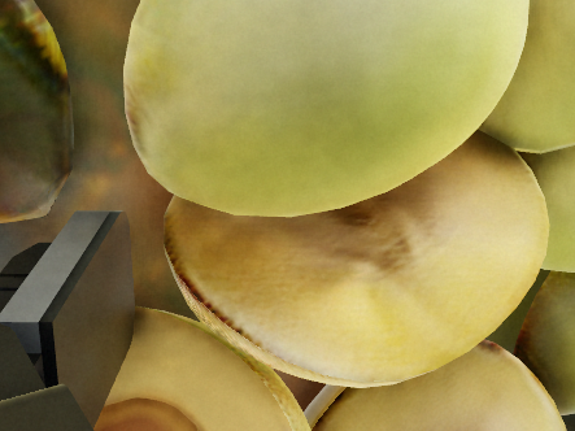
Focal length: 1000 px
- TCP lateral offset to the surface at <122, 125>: 4 cm left
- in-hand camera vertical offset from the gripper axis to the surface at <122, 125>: 2 cm up
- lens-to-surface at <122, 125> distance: 17 cm
